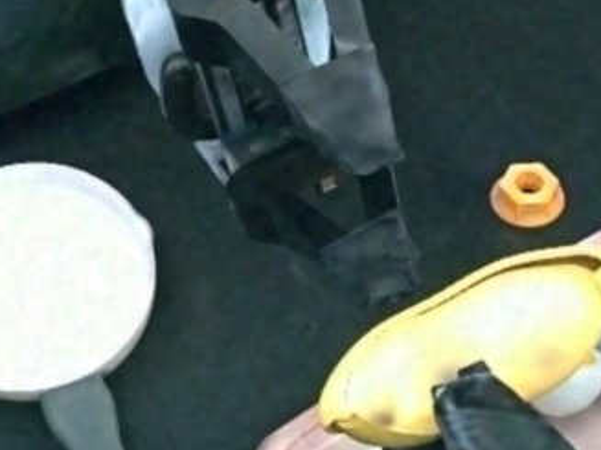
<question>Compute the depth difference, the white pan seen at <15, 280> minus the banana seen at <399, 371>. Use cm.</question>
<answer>36.0</answer>
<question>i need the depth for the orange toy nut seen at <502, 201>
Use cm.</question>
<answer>73.5</answer>
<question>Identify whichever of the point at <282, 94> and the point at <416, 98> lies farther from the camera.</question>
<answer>point at <416, 98></answer>
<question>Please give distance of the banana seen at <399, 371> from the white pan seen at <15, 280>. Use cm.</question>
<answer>39.3</answer>
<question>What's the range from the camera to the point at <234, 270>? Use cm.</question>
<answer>72.2</answer>
